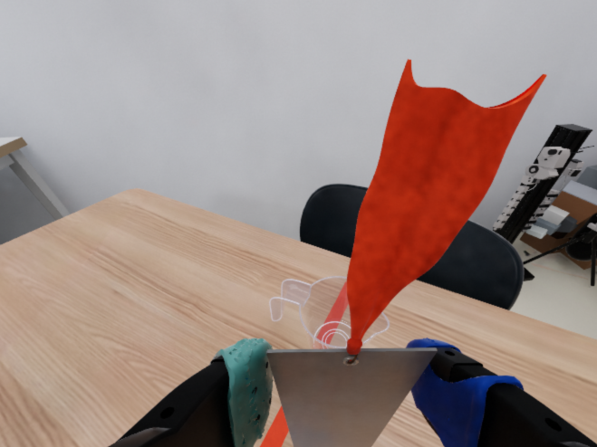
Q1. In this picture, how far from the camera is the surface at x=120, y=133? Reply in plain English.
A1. Around 97.7cm.

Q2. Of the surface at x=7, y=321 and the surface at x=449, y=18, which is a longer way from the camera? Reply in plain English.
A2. The surface at x=449, y=18 is the more distant one.

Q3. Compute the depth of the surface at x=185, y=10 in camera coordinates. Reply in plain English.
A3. I'd say 79.1cm.

